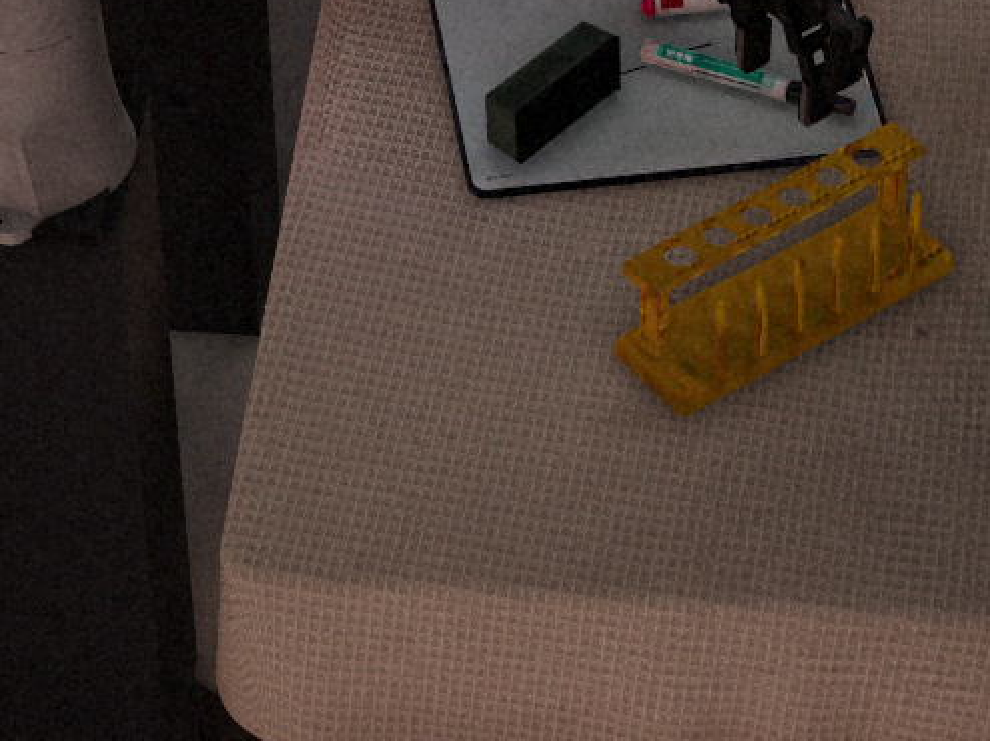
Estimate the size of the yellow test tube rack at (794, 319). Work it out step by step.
Physical span ≈ 22.9 cm
Opposite edges: (619, 358), (921, 195)
Span in pixels = √((921 − 619)² + (358 − 195)²) = 343 px
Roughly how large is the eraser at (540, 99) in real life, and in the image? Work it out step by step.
Physical span ≈ 11.8 cm
Opposite edges: (487, 141), (619, 39)
Span in pixels = √((619 − 487)² + (141 − 39)²) = 167 px
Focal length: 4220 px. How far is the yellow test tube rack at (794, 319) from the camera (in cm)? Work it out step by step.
Distance = focal length × physical span ÷ span in pixels = 4220 × 22.9 ÷ 343 = 281.7 cm
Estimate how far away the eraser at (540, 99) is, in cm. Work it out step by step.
Distance = focal length × physical span ÷ span in pixels = 4220 × 11.8 ÷ 167 = 298.2 cm
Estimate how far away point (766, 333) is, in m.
2.789
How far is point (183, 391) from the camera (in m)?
3.621
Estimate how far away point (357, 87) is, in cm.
299.5
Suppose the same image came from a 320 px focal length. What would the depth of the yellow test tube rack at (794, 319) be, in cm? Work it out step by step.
Distance = focal length × physical span ÷ span in pixels = 320 × 22.9 ÷ 343 = 21.4 cm
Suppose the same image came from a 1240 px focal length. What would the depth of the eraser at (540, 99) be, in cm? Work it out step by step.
Distance = focal length × physical span ÷ span in pixels = 1240 × 11.8 ÷ 167 = 87.6 cm
